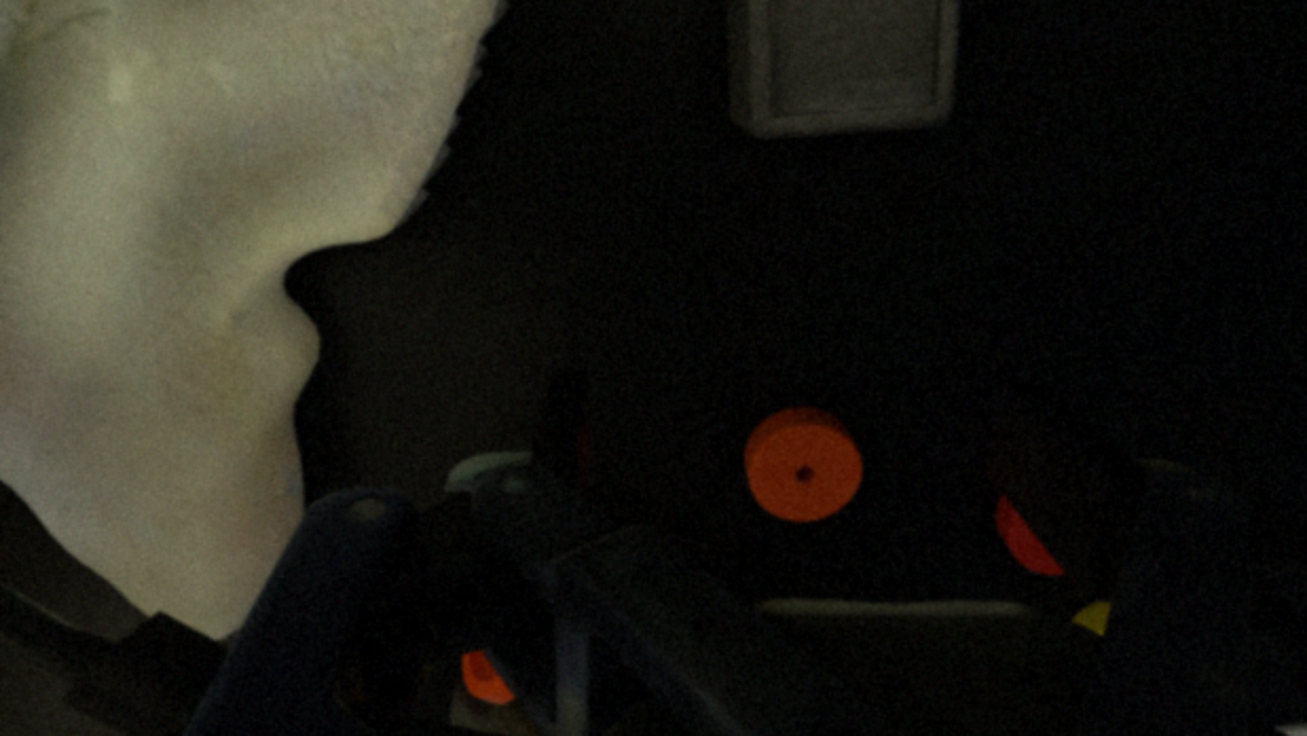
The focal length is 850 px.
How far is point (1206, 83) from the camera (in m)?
0.228
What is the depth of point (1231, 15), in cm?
22.2
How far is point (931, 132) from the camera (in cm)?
23.1
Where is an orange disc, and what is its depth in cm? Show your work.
Pixel: (813, 451)
Edge pixels: (776, 413), (827, 516)
Size in pixels = √((827 − 776)² + (516 − 413)²) = 115 px
Real size ≈ 3.5 cm
Distance from the camera = focal length × real size / size in pixels = 850 × 3.5 / 115 = 25.9 cm
